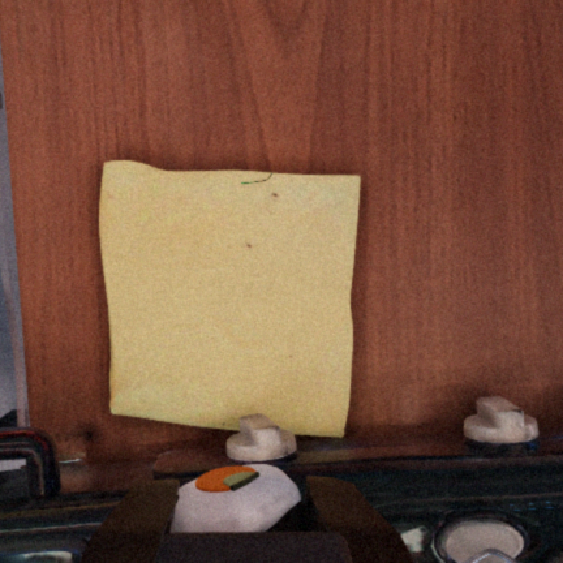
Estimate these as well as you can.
- What 3D move, in the hand's own frame, puts the fingertips on the yellow cloth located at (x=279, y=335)? A rough figure will do.
- 0.02 meters right, 0.01 meters up, 0.10 meters forward
